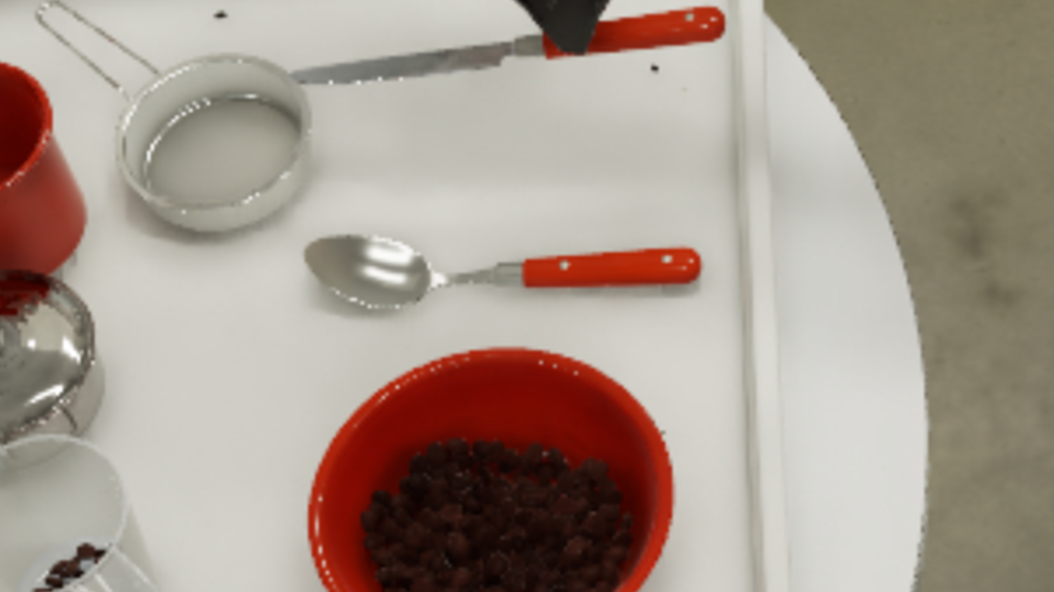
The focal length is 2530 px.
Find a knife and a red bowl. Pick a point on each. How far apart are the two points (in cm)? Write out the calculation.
Knife: at (463, 61), depth: about 120.8 cm
Red bowl: at (548, 394), depth: about 115.7 cm
Gap across the image: about 16.7 cm
Depth gap = 120.8 - 115.7 = 5.1 cm
Total distance = sqrt(gap across the image^2 + depth gap^2) = sqrt(16.7^2 + 5.1^2) = 17.5 cm
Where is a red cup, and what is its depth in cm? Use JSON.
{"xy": [8, 187], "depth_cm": 119.6}
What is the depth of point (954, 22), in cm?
223.3
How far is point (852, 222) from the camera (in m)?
1.25
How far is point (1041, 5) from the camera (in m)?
2.23
